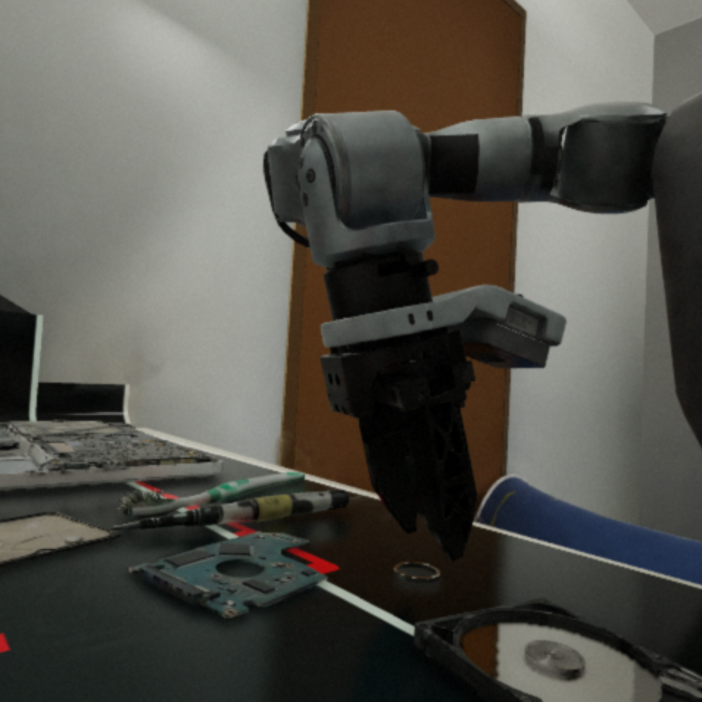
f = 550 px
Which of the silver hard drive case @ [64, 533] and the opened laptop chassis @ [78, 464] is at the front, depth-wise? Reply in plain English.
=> It looks like the silver hard drive case is nearer.
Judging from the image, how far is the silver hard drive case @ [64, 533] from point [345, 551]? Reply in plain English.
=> That's roughly 160 millimeters.
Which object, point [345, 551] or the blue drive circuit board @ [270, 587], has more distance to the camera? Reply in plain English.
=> Point [345, 551] is the farther one.
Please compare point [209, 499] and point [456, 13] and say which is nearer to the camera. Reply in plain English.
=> It looks like point [209, 499] is nearer.
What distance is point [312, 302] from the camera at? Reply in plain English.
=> Somewhere near 1109 millimeters.
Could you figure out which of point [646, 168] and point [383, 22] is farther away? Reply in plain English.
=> Point [383, 22], by depth.
